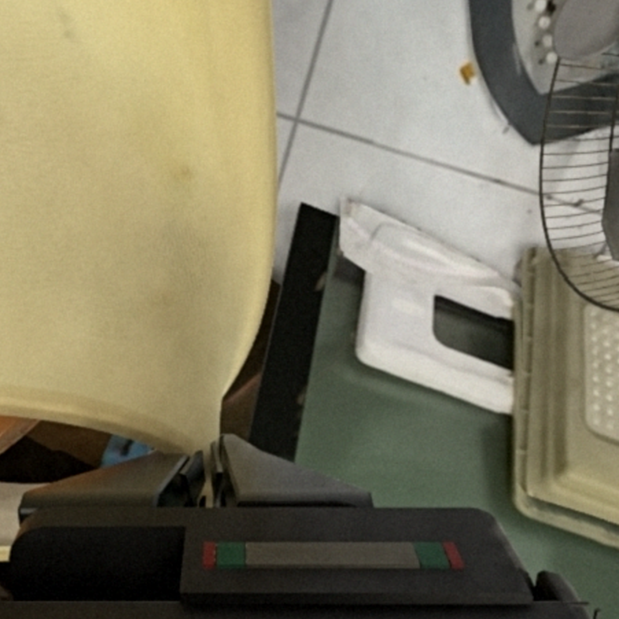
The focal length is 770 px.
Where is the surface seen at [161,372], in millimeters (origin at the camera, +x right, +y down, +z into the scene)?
(-30, 13, 153)

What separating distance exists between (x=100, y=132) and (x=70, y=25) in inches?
0.86

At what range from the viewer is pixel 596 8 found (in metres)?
0.583

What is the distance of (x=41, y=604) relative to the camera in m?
0.088

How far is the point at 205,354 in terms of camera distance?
171 mm

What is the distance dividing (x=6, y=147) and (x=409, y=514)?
103 mm

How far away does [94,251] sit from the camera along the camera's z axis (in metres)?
0.150

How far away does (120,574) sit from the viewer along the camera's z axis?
0.344ft

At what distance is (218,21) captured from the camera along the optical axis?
0.175 meters

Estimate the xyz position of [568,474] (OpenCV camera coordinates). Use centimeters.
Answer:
(25.0, 16.3, 76.9)

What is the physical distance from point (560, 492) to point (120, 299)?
69.7 centimetres

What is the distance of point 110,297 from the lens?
0.149 m

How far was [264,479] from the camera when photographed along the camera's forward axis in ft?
0.406
